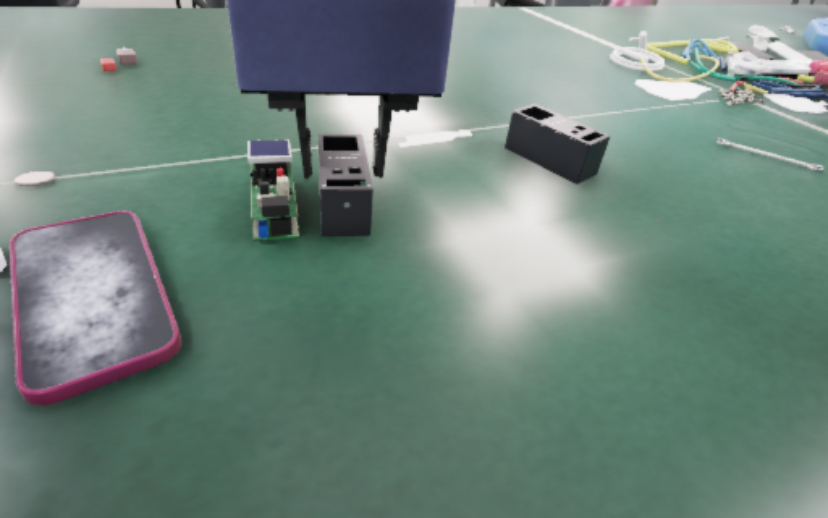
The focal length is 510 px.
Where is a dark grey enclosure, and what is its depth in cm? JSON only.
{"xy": [343, 156], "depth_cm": 42.0}
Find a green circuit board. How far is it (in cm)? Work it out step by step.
Pixel: (277, 224)
Edge pixels: (250, 191), (293, 188)
Apparent size = sqrt((293 - 250)^2 + (191 - 188)^2) = 43 px
Physical size ≈ 3.4 cm
Depth = focal length * physical size / apparent size = 510 * 3.4 / 43 = 40.3 cm
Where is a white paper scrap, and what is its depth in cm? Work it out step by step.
Pixel: (681, 88)
Edge pixels: (642, 88), (701, 92)
Apparent size = sqrt((701 - 642)^2 + (92 - 88)^2) = 59 px
Physical size ≈ 9.4 cm
Depth = focal length * physical size / apparent size = 510 * 9.4 / 59 = 81.3 cm
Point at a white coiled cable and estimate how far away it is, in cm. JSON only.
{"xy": [641, 50], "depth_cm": 92.4}
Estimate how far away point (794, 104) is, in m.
0.783
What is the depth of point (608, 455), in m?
0.272
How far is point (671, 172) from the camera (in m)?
0.556
